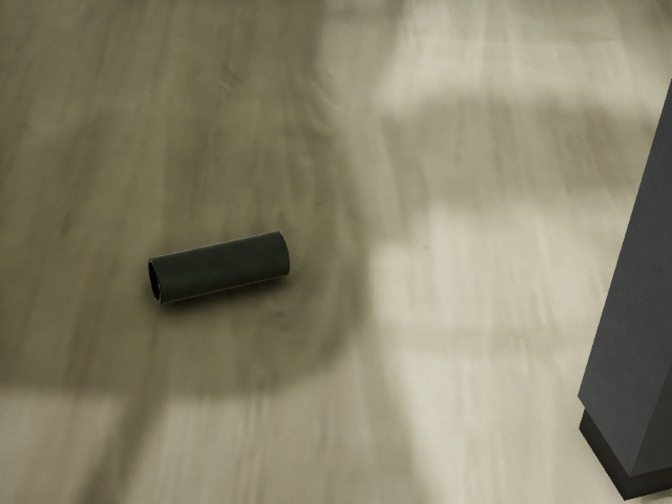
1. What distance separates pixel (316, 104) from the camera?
Roughly 64.5 centimeters from the viewpoint.
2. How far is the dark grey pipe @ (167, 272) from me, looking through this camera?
I'd estimate 50.5 centimeters.
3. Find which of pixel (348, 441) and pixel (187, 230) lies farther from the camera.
Pixel (187, 230) is the farther one.
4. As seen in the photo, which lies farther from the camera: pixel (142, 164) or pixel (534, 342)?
I'd go with pixel (142, 164).
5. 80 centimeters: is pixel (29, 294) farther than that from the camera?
No.
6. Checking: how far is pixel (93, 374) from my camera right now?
The depth is 48.4 centimeters.
